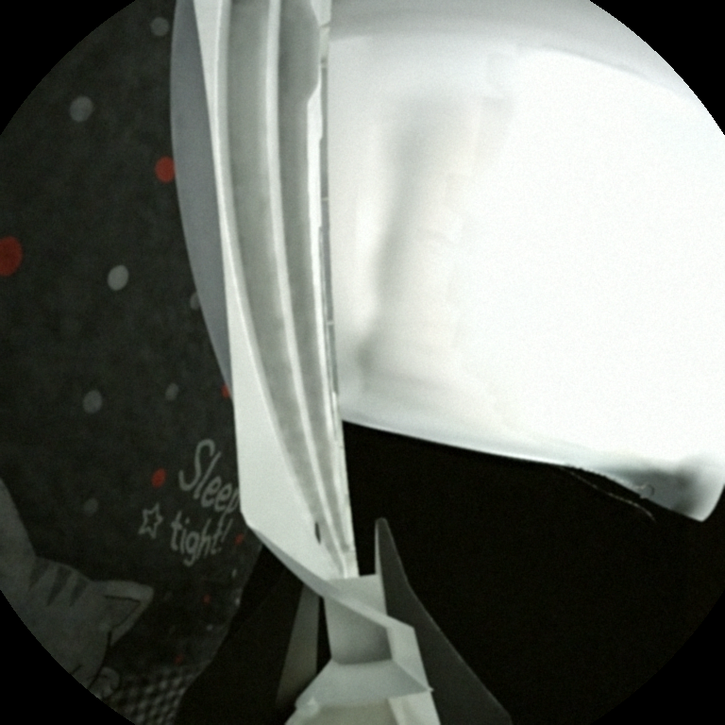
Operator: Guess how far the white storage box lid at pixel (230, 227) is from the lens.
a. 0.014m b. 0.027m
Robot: b.
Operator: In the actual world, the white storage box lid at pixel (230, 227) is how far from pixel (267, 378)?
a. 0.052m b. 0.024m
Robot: b.
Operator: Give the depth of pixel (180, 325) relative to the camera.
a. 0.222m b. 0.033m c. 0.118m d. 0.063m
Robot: c.
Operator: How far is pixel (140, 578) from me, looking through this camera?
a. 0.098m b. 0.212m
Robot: a.
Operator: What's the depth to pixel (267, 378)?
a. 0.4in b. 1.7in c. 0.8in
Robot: b.
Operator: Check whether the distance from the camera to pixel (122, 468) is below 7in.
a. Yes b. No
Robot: a.
